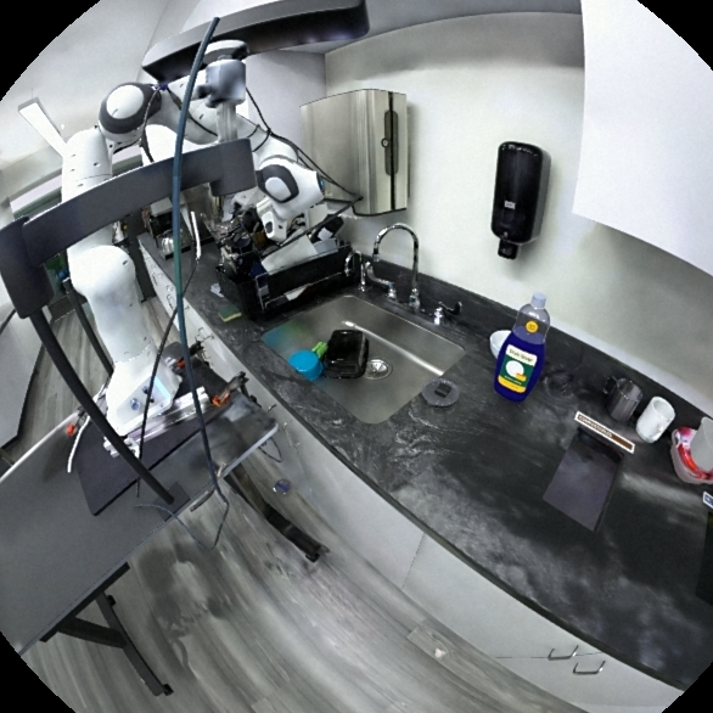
(1) Depth ordering question: the black drying rack at (330, 268) in front of the red lidded plastic container at (681, 439) relative to the camera?
Solution: no
(2) Estimate how far from the lens the spot at pixel (531, 260) is. Use inches.
Solution: approx. 27.9 inches
(3) Can you tell how far the blue dish soap bottle at (533, 316) is from the camera, in inches?
Solution: approx. 21.3 inches
(4) Please give distance of the spot at pixel (531, 260) from the blue dish soap bottle at (533, 316). Use inches.
Solution: approx. 10.6 inches
(5) What is the direct line distance between the black drying rack at (330, 268) and the red lidded plastic container at (681, 439), in inches?
Solution: approx. 47.8 inches
(6) please estimate depth for the spot at pixel (318, 214)
Use inches.
Solution: approx. 50.8 inches
